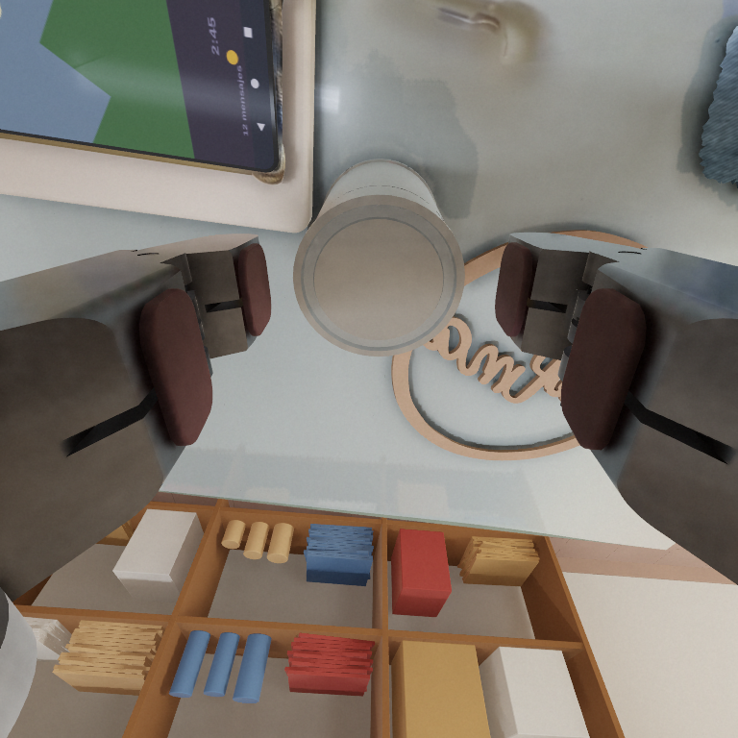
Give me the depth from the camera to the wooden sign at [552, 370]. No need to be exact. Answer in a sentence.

The camera is separated from the wooden sign at [552, 370] by 26 centimeters.

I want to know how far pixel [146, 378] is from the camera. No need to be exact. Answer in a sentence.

Pixel [146, 378] has a depth from the camera of 6 centimeters.

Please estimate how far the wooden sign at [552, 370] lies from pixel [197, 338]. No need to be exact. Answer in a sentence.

Measured point to point, the wooden sign at [552, 370] and pixel [197, 338] are 25 centimeters apart.

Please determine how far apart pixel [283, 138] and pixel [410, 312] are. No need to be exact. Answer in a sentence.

The 3D distance between pixel [283, 138] and pixel [410, 312] comes to 11 centimeters.

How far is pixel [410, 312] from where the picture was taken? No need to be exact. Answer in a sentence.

Pixel [410, 312] has a depth from the camera of 15 centimeters.

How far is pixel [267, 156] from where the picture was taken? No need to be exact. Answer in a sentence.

The distance between the lens and pixel [267, 156] is 17 centimeters.

